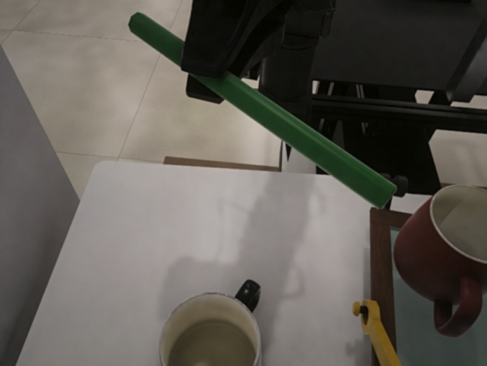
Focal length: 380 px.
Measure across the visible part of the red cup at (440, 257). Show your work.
Actual span ≈ 12.6 cm
Edges: (440, 190), (440, 334)
Apparent span = 334 - 190 = 144 px
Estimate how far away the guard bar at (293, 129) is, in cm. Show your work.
Actual span ≈ 1.2 cm
Edges: (285, 142), (300, 120)
Apparent span = √((300 - 285)² + (142 - 120)²) = 27 px
Depth = focal length × actual span / apparent span = 380 × 1.2 / 27 = 16.9 cm
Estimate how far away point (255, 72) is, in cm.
28.7
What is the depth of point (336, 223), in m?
0.492
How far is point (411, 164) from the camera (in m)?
0.968
